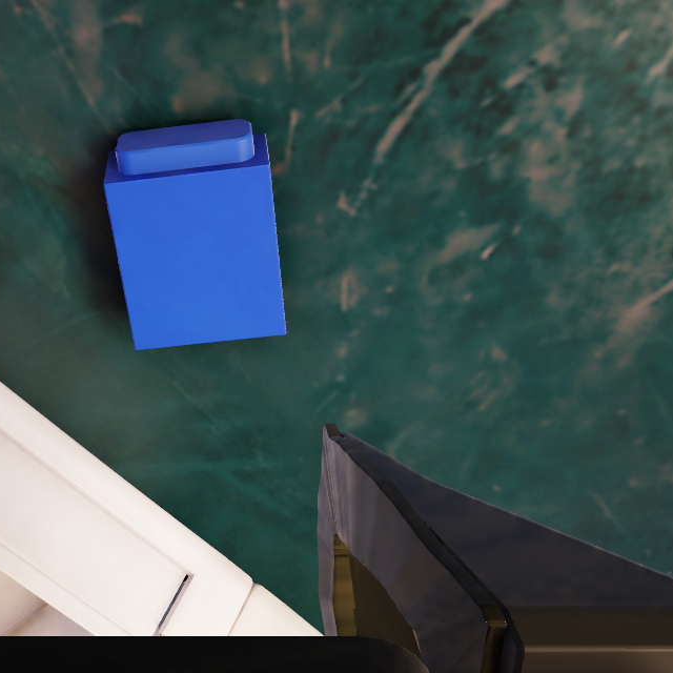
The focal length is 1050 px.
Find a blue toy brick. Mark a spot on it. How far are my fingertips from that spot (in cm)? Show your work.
Where the fingertips would meet: at (145, 485), depth ≈ 15.1 cm
Blue toy brick: at (190, 253), depth ≈ 20.8 cm
Forward = object depth − fingertip depth = 20.8 − 15.1 = 5.7 cm
Right of the fingertips ≈ 0.6 cm
Down from the fingertips ≈ -3.8 cm
Distance = √(forward² + right² + down²) = √(5.7² + 0.6² + (-3.8)²) = 6.9 cm
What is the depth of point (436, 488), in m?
0.112
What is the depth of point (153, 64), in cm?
20.3
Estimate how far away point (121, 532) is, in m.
0.224
